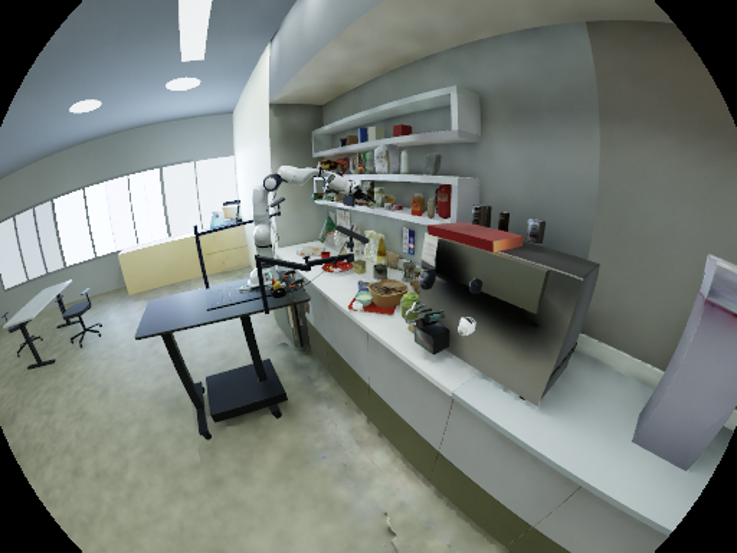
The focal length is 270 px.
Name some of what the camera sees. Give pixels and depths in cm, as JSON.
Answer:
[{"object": "basket", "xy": [399, 288], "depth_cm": 164.9}, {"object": "kitchen appliance", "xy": [503, 317], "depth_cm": 81.6}]

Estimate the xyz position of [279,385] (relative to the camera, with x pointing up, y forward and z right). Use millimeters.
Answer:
(-825, 1894, -672)

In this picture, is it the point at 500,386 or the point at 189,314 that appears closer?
the point at 500,386

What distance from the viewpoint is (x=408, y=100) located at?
1.343 metres

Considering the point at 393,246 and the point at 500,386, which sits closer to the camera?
the point at 500,386

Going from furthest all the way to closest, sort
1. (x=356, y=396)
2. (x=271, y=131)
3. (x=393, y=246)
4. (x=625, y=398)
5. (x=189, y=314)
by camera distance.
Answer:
(x=271, y=131) → (x=393, y=246) → (x=356, y=396) → (x=189, y=314) → (x=625, y=398)

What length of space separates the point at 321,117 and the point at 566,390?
3.110 m

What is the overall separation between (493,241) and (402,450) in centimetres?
130.9

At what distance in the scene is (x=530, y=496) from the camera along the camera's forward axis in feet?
2.133

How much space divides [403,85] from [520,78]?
2.912ft

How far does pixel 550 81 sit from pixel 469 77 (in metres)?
0.482

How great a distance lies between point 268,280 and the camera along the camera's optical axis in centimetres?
173.4

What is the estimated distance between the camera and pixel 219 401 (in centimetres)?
167.7

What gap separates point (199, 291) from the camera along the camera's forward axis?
1754mm

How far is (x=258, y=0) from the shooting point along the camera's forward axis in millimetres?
1221

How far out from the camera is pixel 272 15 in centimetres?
148.3

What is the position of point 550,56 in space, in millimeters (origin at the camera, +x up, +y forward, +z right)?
(998, 759, 828)

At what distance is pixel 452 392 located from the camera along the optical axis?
91.5 centimetres
